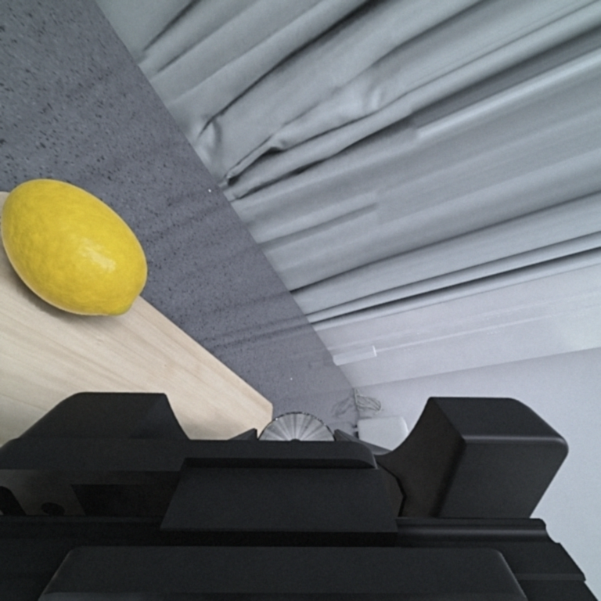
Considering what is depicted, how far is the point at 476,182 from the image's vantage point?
1.590 feet

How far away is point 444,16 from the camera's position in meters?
0.327

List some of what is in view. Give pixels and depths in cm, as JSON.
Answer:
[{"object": "yellow lemon", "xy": [41, 215], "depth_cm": 13.6}]

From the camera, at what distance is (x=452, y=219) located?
54.5 centimetres

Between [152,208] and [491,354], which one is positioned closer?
[152,208]

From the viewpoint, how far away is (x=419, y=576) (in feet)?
0.084

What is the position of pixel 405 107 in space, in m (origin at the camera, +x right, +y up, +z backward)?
(0.167, 0.306, -0.395)

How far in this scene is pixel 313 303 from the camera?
738 mm

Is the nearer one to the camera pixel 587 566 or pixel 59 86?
pixel 59 86

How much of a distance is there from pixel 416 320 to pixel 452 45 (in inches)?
27.25

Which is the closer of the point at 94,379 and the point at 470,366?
the point at 94,379

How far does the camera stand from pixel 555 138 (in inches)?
16.91

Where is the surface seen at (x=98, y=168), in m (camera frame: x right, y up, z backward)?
(-0.204, 0.133, -0.251)

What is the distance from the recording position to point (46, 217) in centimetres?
13.6

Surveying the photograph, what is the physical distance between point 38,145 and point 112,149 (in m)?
0.077

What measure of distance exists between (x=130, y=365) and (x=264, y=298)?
33.8 cm

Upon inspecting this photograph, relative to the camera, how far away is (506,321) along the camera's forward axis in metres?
0.857

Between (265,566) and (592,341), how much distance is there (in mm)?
1436
